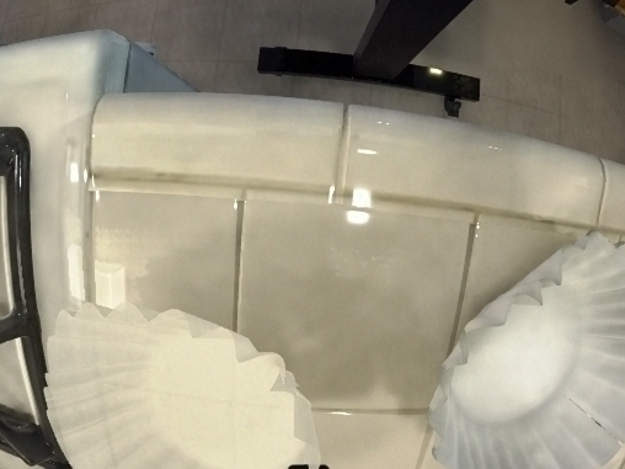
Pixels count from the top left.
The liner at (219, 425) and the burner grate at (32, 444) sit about 15.5 cm from each other.
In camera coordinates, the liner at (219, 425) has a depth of 16.8 cm.
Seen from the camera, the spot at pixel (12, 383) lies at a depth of 20.1 cm.
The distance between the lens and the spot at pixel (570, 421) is 16.7 cm.
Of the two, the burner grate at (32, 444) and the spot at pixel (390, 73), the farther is the spot at pixel (390, 73).
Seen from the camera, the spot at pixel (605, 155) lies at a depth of 109.9 cm.
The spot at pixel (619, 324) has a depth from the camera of 15.9 cm.
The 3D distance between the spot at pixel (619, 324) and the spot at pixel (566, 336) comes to 3.4 cm.
